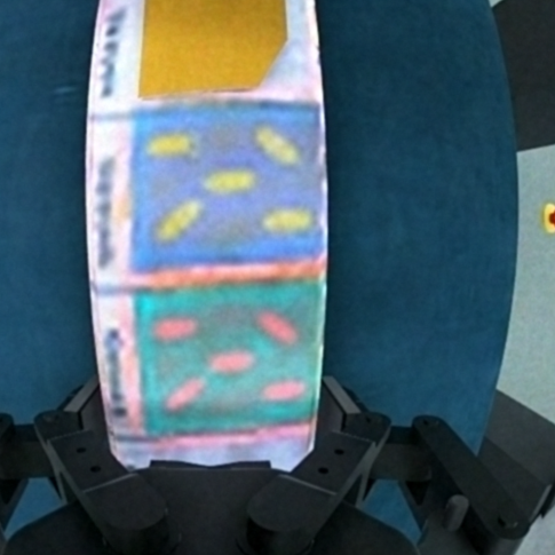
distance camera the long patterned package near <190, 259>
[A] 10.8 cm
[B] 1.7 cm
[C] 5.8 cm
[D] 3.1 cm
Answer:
A
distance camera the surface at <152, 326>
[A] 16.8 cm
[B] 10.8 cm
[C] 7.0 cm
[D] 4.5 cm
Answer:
B
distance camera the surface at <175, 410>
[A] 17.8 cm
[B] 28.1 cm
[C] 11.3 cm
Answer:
C
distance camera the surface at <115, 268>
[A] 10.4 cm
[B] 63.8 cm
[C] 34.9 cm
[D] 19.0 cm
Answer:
A
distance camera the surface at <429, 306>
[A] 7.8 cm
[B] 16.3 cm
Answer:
B
